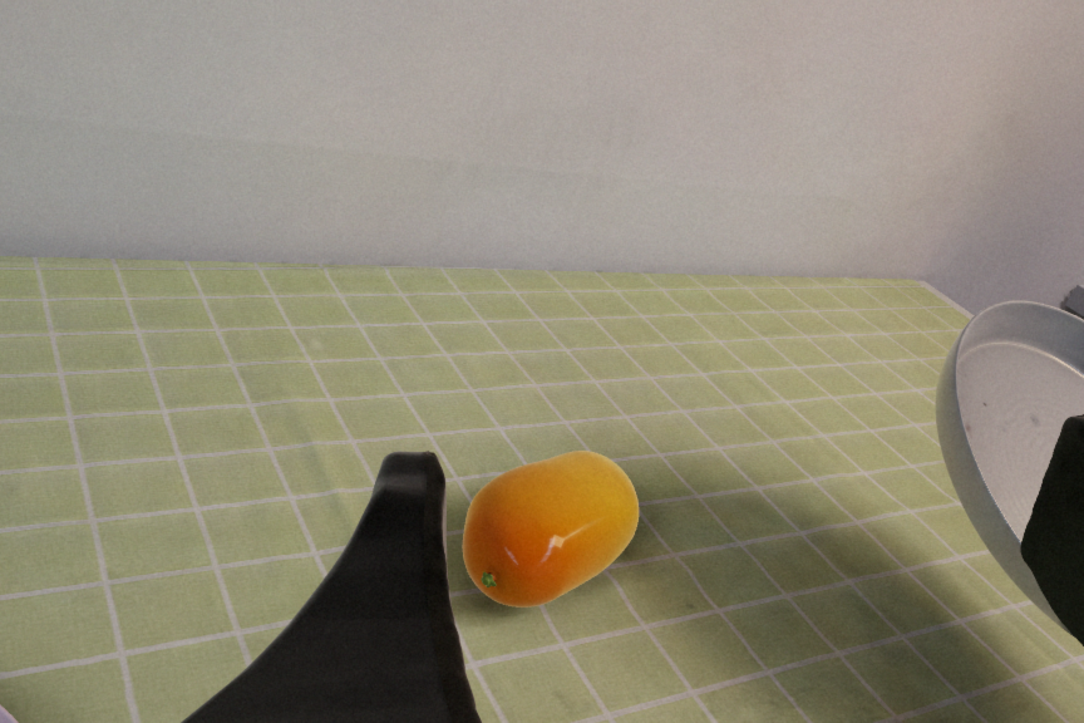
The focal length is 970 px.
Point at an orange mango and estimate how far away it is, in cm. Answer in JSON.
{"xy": [531, 525], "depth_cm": 43.2}
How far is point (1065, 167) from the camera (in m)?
0.957
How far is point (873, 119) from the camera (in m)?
0.826
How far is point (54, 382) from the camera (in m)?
0.523
